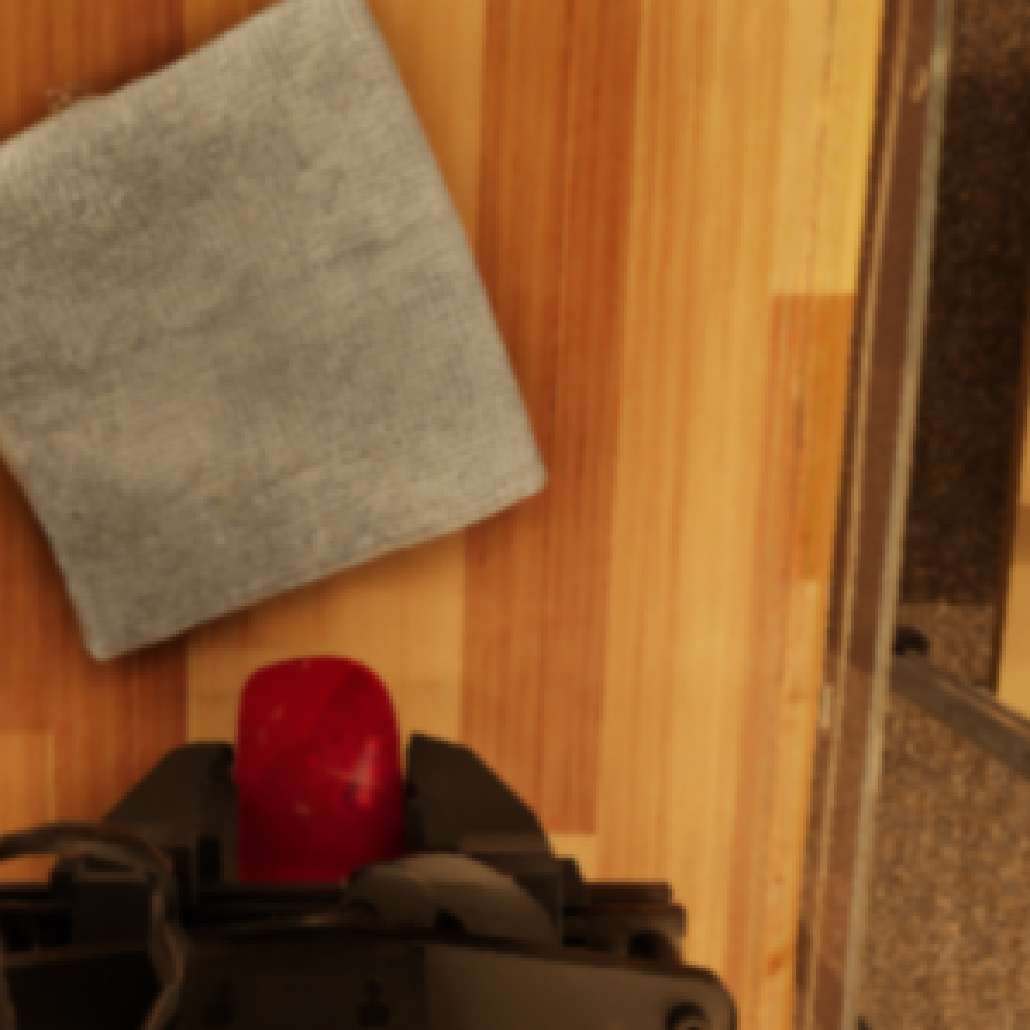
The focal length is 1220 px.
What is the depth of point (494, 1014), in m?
0.142
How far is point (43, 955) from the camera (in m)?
0.143
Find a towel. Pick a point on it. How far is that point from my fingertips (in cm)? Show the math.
Where the fingertips would meet: pixel (322, 827), depth ≈ 20.7 cm
Towel: pixel (225, 270), depth ≈ 23.8 cm
Ahead = object depth - fingertip depth = 23.8 - 20.7 = 3.1 cm
Right of the fingertips ≈ -2.0 cm
Down from the fingertips ≈ -10.2 cm
Distance = sqrt(ahead^2 + right^2 + down^2) = sqrt(3.1^2 + (-2.0)^2 + (-10.2)^2) = 10.8 cm
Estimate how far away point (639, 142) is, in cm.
24.1
